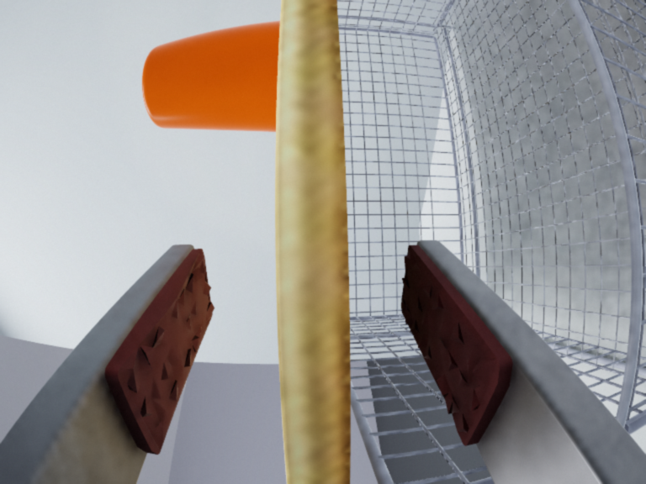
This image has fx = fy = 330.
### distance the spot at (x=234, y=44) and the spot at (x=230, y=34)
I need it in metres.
0.009 m

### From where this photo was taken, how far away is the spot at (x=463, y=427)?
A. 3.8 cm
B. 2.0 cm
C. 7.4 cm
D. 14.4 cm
A

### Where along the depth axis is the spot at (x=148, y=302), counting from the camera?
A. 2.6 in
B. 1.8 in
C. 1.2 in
B

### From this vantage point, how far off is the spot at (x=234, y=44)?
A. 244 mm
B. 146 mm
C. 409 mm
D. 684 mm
B

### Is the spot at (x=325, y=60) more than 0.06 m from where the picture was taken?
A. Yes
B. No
B

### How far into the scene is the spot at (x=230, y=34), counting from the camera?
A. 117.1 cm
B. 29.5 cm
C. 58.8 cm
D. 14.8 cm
D

